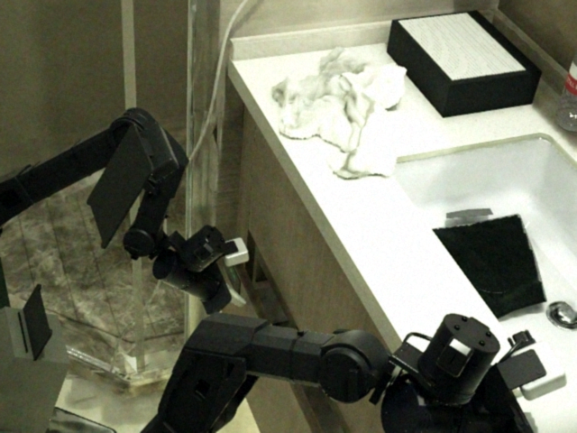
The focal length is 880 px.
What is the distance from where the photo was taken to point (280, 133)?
4.495 ft

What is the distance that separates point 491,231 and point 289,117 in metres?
0.374

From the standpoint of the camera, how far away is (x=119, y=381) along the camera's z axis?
2.021 m

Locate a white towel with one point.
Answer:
(312, 105)

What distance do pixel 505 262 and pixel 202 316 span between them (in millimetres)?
815

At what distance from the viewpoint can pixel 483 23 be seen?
5.133 feet

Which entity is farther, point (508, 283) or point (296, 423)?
point (296, 423)

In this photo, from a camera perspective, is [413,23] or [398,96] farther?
[413,23]

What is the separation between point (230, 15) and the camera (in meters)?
1.490

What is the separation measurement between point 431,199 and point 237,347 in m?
0.640

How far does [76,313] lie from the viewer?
2200 millimetres

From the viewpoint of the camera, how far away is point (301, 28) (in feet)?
5.109

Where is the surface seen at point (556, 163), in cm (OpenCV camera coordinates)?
(43.6, -8.6, 143.1)

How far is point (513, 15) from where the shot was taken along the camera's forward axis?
1641 millimetres

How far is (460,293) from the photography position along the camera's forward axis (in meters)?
1.136

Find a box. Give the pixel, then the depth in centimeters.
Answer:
[463, 53], 147.2 centimeters

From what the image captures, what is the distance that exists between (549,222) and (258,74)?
54.5cm

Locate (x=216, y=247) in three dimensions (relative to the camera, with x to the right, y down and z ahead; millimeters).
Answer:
(-120, 52, 1477)

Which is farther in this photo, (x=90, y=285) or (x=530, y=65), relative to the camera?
(x=90, y=285)
